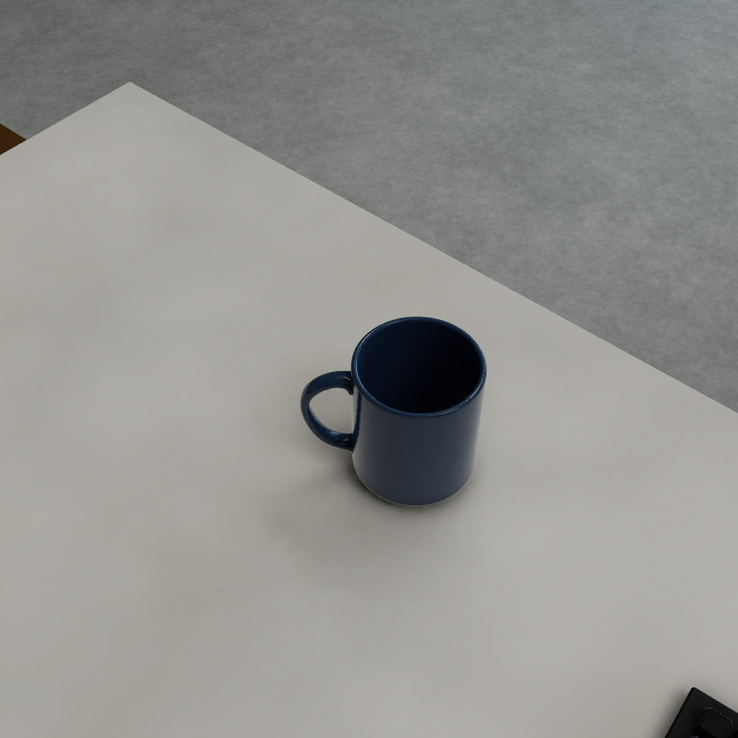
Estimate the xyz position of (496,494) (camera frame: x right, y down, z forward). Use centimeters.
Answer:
(8.2, 8.0, 65.4)

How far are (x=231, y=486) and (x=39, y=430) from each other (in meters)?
0.141

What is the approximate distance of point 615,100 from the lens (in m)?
2.192

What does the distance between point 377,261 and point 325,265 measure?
0.041 metres

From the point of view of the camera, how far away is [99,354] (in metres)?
0.733

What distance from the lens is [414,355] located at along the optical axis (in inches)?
25.54

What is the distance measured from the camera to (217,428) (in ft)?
2.259

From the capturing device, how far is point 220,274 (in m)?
0.788

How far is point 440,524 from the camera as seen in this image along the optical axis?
2.096ft

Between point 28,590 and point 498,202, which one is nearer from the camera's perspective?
point 28,590

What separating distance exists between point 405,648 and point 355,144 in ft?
5.338

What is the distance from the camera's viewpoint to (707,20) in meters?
2.409

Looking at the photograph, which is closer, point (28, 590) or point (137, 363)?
point (28, 590)

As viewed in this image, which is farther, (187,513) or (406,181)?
(406,181)

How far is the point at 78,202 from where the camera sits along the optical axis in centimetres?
84.5

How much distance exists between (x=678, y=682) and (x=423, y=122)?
5.620 ft

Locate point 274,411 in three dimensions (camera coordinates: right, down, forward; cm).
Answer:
(-6.4, 2.9, 69.8)
